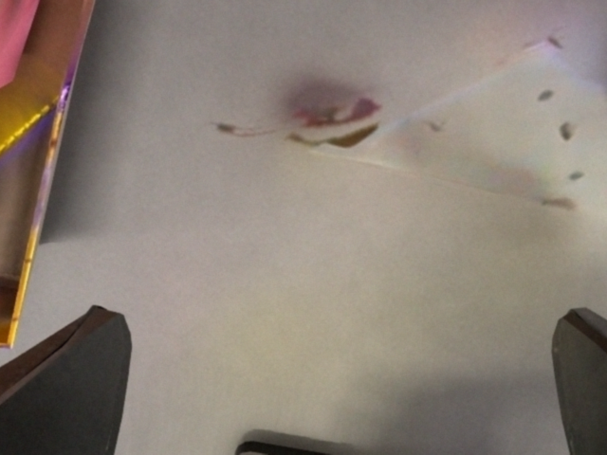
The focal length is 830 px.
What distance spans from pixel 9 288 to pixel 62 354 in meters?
0.309

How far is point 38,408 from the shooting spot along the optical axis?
110 millimetres

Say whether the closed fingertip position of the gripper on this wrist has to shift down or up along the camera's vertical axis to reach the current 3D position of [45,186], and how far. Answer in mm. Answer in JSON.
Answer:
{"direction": "up", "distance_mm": 31}

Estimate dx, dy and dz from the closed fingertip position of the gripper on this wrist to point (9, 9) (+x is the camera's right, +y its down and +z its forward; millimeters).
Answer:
(-114, -93, 164)

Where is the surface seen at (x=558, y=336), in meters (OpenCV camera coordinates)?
(0.045, 0.019, 0.147)

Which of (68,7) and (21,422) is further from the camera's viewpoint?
(68,7)

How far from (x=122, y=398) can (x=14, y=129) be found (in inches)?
10.30

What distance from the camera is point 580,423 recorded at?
13.4 cm

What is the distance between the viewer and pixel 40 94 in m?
0.373

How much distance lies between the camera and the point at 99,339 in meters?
0.136

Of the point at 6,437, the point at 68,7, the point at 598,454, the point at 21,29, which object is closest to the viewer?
the point at 6,437

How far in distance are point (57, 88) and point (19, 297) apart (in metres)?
0.094

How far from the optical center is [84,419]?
0.129 metres

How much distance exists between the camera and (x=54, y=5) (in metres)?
0.359

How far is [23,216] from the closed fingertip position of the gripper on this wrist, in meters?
0.285

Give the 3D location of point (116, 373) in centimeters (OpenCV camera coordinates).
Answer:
(-3.3, 2.5, 14.6)

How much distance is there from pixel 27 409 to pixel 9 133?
0.299 meters

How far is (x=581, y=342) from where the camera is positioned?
13.1 centimetres

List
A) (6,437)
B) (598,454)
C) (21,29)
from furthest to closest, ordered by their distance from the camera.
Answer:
1. (21,29)
2. (598,454)
3. (6,437)

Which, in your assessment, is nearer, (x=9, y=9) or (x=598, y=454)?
(x=598, y=454)

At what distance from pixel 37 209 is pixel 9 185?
0.041 m

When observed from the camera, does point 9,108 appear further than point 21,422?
Yes

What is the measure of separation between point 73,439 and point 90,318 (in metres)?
0.022

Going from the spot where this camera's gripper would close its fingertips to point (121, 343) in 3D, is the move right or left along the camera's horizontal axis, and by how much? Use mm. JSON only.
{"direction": "left", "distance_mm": 38}

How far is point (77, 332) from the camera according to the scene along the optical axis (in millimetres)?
132

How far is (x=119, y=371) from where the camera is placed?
148mm

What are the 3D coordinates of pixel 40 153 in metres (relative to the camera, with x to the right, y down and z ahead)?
(-0.120, -0.034, 0.383)
